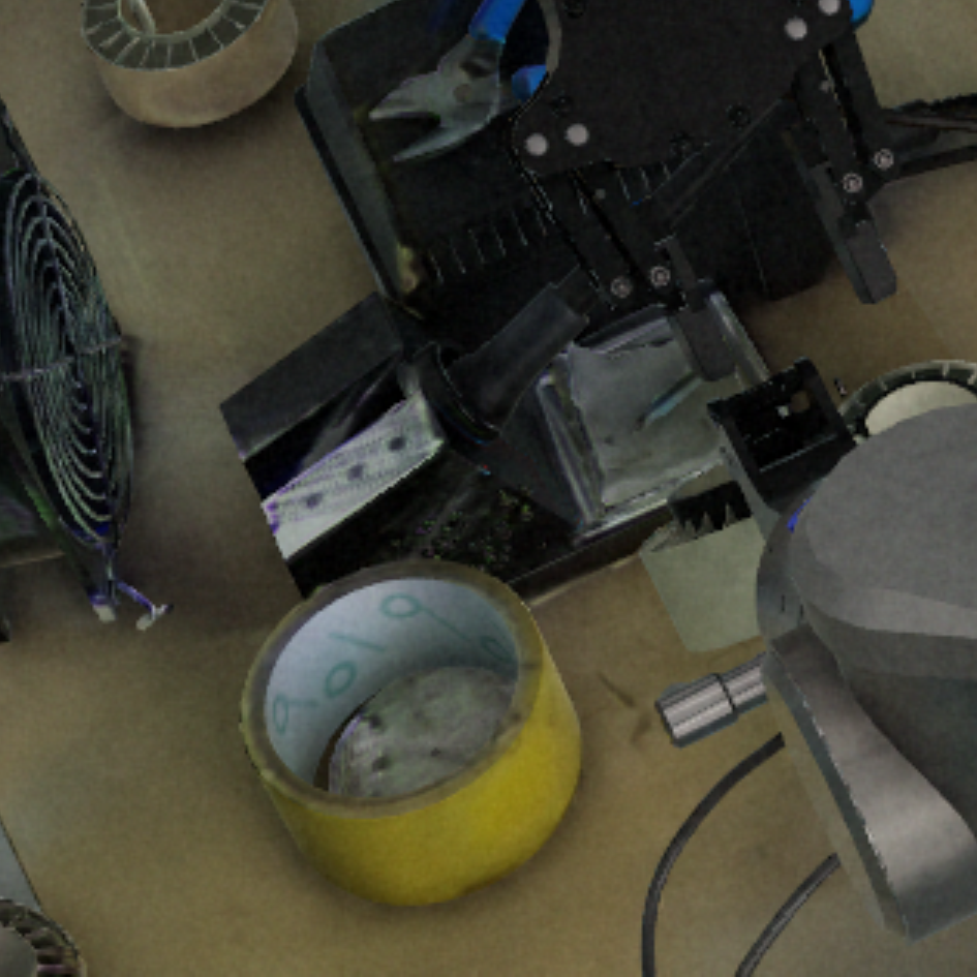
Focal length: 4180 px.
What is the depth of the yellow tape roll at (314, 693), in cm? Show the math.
True size ≈ 9.9 cm
Edge pixels: (337, 580), (489, 884)
Apparent size = √((489 - 337)² + (884 - 580)²) = 340 px
Depth = focal length · true size / apparent size = 4180 · 9.9 / 340 = 121.7 cm
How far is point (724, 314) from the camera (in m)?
1.275
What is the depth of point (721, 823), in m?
1.185
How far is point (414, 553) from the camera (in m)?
1.216
